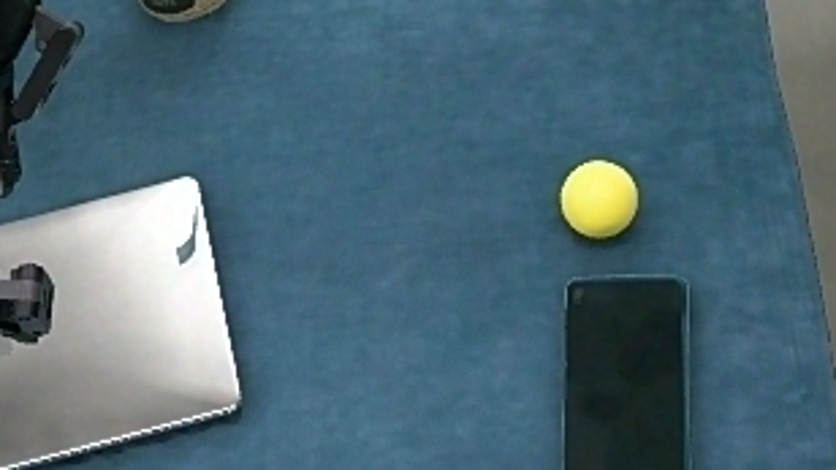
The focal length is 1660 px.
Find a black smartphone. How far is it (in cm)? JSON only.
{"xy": [617, 376], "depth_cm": 103.7}
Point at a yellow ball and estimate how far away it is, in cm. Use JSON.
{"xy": [593, 199], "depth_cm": 108.8}
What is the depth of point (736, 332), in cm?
106.2
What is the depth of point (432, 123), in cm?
121.0
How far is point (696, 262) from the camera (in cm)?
110.2
